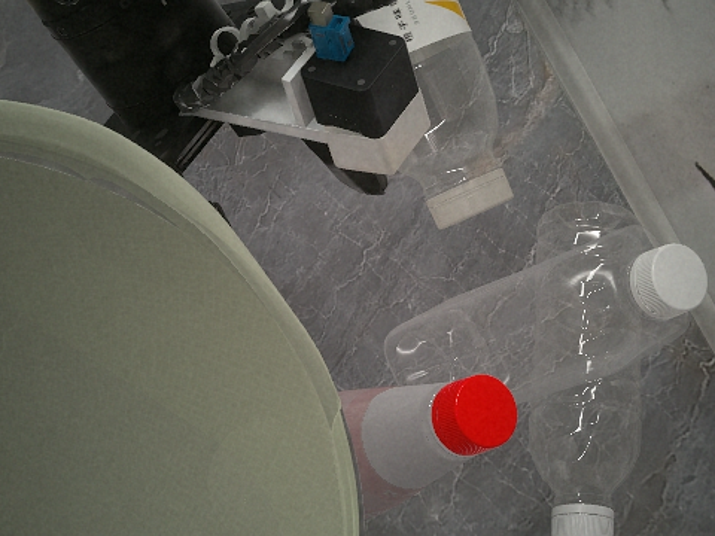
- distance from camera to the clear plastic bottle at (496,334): 39.4 inches
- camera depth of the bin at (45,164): 27.9 inches
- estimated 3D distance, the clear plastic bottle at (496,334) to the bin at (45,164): 13.4 inches
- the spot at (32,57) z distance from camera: 40.5 inches
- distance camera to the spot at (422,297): 43.5 inches
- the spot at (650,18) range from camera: 46.5 inches
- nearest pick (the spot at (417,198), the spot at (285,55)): the spot at (285,55)
